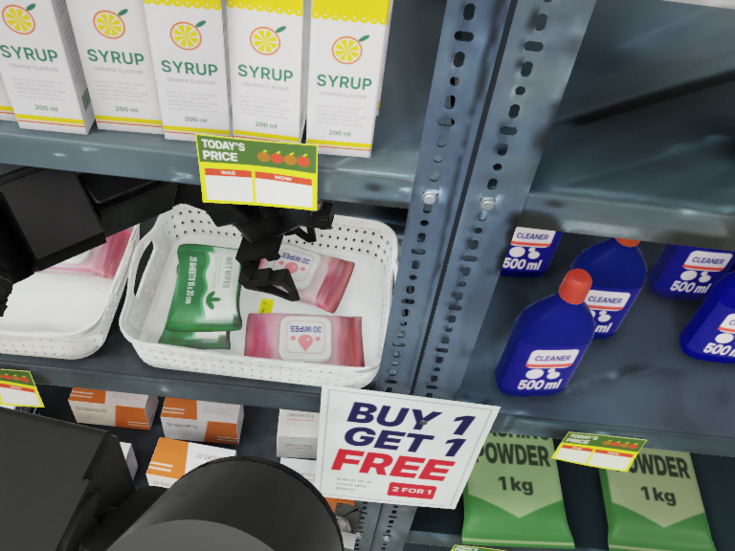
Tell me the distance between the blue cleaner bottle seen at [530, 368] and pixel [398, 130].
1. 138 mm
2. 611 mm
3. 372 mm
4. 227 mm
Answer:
3
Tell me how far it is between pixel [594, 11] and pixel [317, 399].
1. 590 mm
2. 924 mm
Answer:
1
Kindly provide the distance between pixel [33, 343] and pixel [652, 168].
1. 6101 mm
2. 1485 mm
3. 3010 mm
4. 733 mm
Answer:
4
